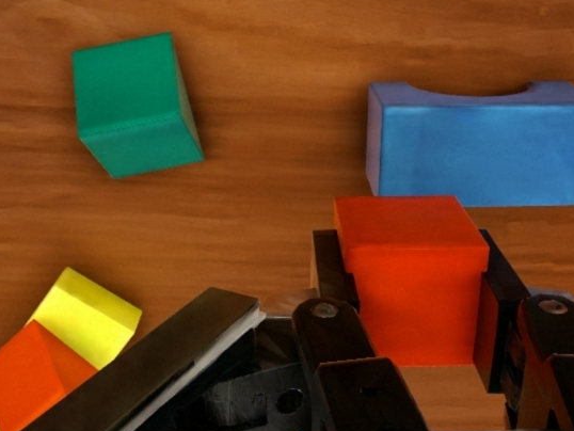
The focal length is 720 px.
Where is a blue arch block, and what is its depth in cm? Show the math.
Pixel: (459, 155)
Edge pixels: (486, 97), (486, 206)
Size in the image = 206 − 97 = 109 px
Actual size ≈ 3.0 cm
Distance from the camera = focal length × actual size / size in the image = 720 × 3.0 / 109 = 19.8 cm
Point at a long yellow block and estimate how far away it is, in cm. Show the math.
Pixel: (95, 330)
Edge pixels: (45, 296), (125, 344)
Size in the image = √((125 − 45)² + (344 − 296)²) = 93 px
Actual size ≈ 2.9 cm
Distance from the camera = focal length × actual size / size in the image = 720 × 2.9 / 93 = 22.5 cm
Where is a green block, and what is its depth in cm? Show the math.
Pixel: (124, 123)
Edge pixels: (119, 41), (146, 171)
Size in the image = √((146 − 119)² + (171 − 41)²) = 133 px
Actual size ≈ 3.9 cm
Distance from the camera = focal length × actual size / size in the image = 720 × 3.9 / 133 = 21.1 cm
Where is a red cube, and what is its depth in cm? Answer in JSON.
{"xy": [414, 283], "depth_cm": 14.9}
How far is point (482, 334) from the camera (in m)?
0.149
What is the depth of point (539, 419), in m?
0.111
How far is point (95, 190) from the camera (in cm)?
22.7
